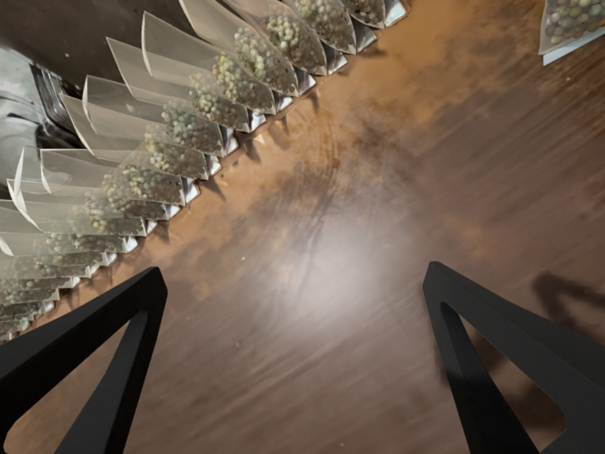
Input: how far is the spot at pixel x=501, y=418 from the spot at pixel x=126, y=311 in real life
Give it in millimetres. Leave out the unit.
Output: 113
Input: What's the camera depth reading for the spot at pixel x=479, y=330 in millimetres? Leave out the unit.
Output: 81
Input: Between the spot at pixel x=501, y=418 and the spot at pixel x=604, y=24, which is nearer the lens?
Output: spot at pixel x=501, y=418
Input: Let me know the depth of the spot at pixel x=45, y=325. Give it in millimetres. Leave out the unit.
Output: 72
Input: Depth of the spot at pixel x=465, y=421 from the viewer in millimetres? Leave out the unit.
Output: 90
